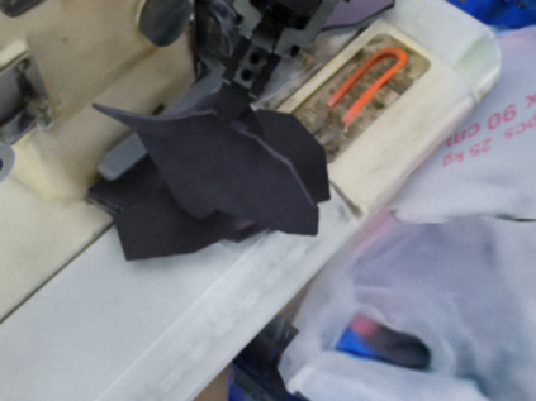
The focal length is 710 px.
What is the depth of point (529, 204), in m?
0.536
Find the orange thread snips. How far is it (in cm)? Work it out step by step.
Location: (347, 118)
Endpoints: (345, 81), (368, 102)
Size in the image = √((368 - 345)² + (102 - 81)²) = 31 px
True size ≈ 2.4 cm
Depth = focal length · true size / size in the image = 710 · 2.4 / 31 = 55.0 cm
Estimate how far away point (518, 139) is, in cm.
56.6
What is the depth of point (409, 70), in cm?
58.4
